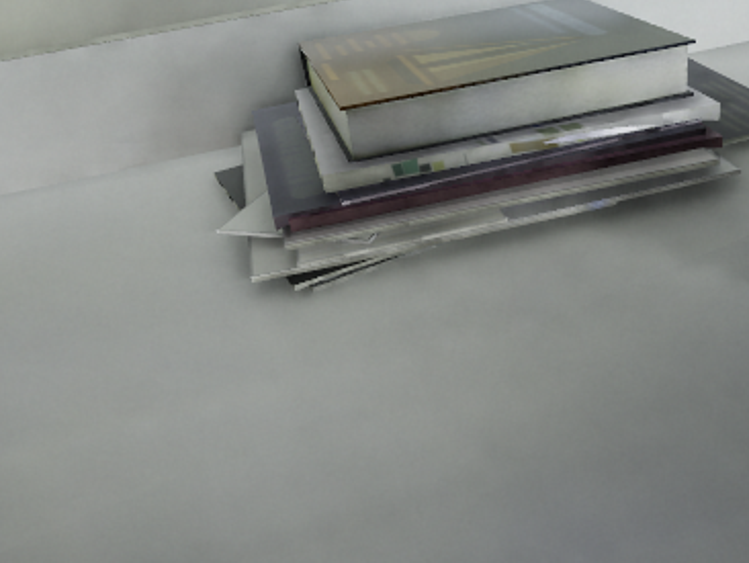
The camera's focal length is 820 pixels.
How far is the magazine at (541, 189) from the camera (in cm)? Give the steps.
True span ≈ 27.1 cm
Endpoints: (284, 237), (720, 157)
Apparent span = sqrt((720 - 284)^2 + (237 - 157)^2) = 443 px
Distance = focal length * true span / apparent span = 820 * 27.1 / 443 = 50.2 cm
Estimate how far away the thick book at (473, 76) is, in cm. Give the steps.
True span ≈ 26.4 cm
Endpoints: (315, 104), (695, 39)
Apparent span = sqrt((695 - 315)^2 + (104 - 39)^2) = 386 px
Distance = focal length * true span / apparent span = 820 * 26.4 / 386 = 56.1 cm
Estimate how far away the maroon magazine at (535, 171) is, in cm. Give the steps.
True span ≈ 27.7 cm
Endpoints: (288, 221), (720, 134)
Apparent span = sqrt((720 - 288)^2 + (221 - 134)^2) = 441 px
Distance = focal length * true span / apparent span = 820 * 27.7 / 441 = 51.5 cm
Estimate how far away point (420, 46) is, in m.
0.60
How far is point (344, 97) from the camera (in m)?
0.51
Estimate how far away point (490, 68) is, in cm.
52.8
